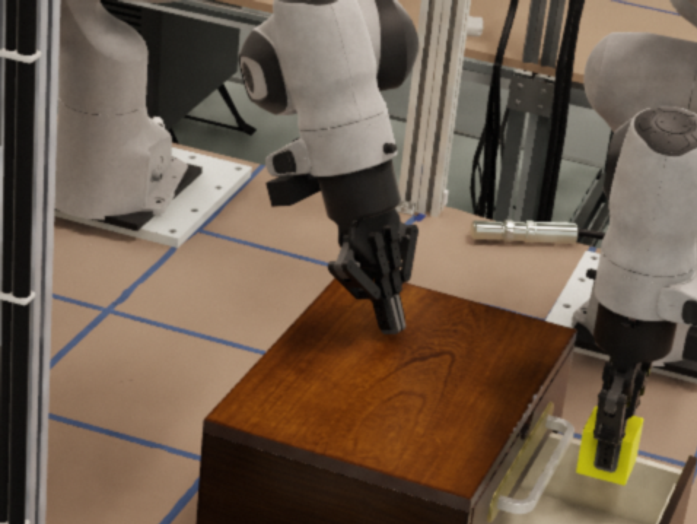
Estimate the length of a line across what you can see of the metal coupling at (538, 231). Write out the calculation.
Real span ≈ 14.9 cm
Edge pixels: (469, 229), (577, 233)
Apparent span = √((577 − 469)² + (233 − 229)²) = 108 px
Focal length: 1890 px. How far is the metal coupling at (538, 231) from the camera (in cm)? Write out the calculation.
Distance = focal length × real span / apparent span = 1890 × 14.9 / 108 = 260.8 cm
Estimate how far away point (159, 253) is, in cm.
243.5
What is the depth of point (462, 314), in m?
1.957
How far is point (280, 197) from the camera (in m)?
1.860
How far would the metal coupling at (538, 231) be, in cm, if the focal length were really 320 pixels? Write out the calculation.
Distance = focal length × real span / apparent span = 320 × 14.9 / 108 = 44.1 cm
